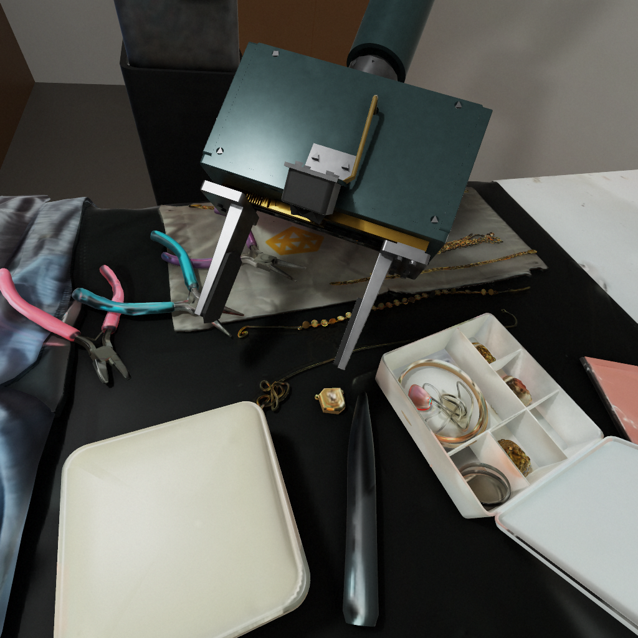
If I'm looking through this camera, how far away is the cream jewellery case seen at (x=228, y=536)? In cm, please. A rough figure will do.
16 cm
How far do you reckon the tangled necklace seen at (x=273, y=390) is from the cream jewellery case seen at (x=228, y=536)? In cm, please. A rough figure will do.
10 cm
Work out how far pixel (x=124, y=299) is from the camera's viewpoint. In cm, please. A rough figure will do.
28 cm
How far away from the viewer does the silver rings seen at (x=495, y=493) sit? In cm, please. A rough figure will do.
22 cm
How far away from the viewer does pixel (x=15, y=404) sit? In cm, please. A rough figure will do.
21 cm
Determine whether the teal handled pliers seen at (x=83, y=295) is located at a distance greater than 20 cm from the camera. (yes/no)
yes
